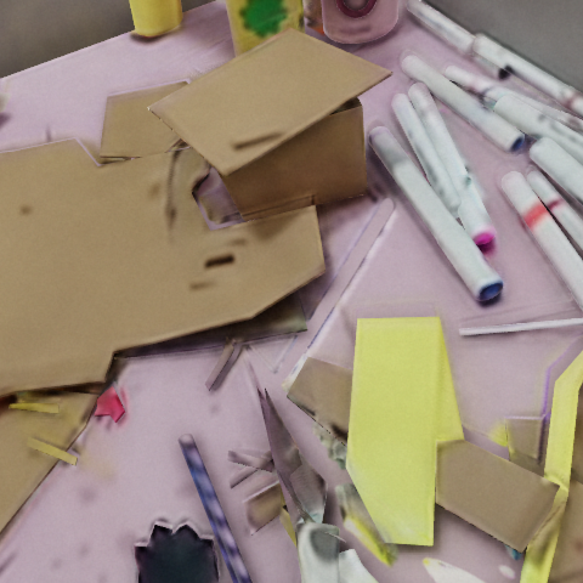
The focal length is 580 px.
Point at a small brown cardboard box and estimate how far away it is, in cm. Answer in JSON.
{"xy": [275, 128], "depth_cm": 32.7}
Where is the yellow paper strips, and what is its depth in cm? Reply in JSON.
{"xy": [414, 388], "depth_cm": 28.9}
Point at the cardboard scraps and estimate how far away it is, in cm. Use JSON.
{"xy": [515, 515], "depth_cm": 24.8}
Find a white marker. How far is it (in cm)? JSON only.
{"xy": [435, 130], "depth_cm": 39.4}
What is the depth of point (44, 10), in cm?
60.6
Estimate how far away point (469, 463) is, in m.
0.26
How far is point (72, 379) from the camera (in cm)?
33.0
